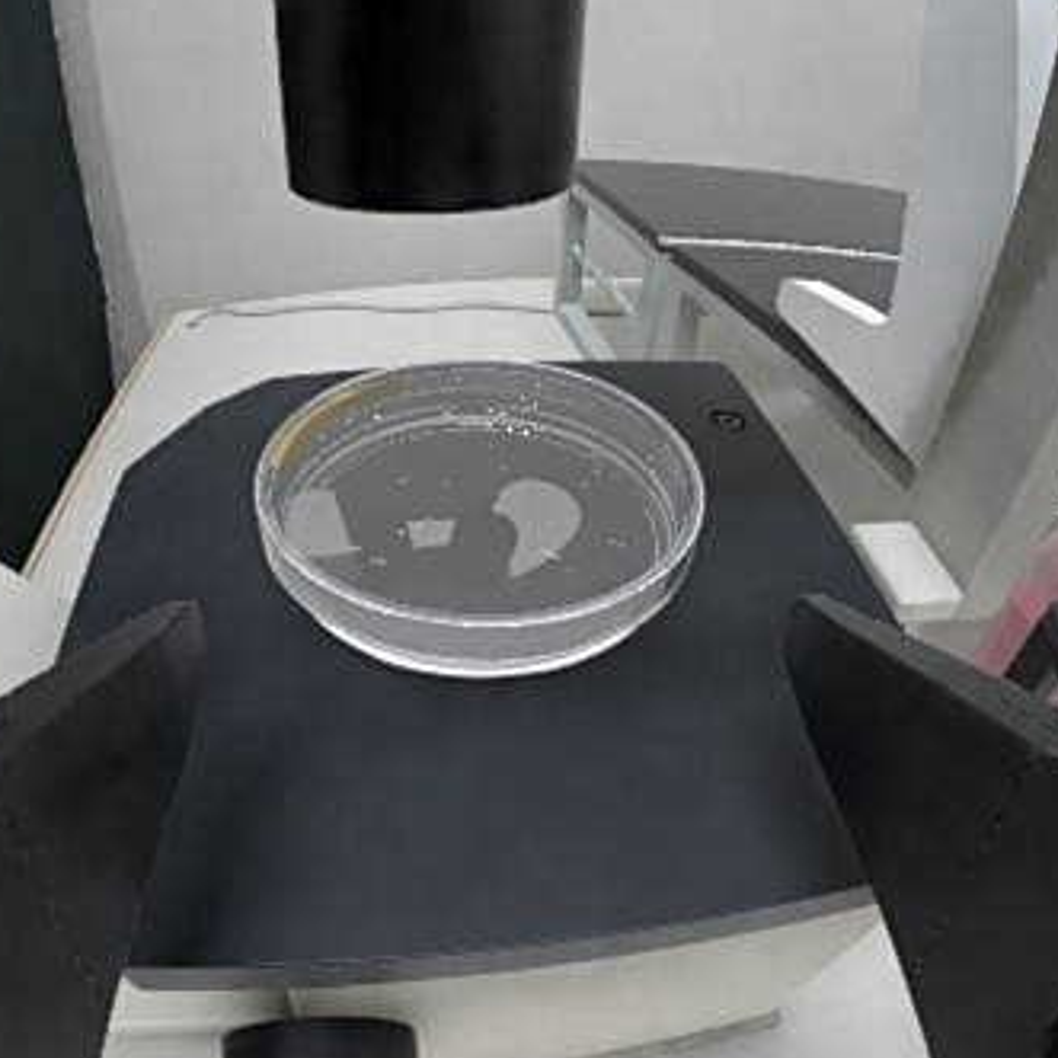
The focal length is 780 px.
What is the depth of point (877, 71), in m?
0.523
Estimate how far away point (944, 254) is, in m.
0.184
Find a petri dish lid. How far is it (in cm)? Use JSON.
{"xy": [445, 500], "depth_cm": 14.9}
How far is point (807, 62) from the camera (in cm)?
51.9
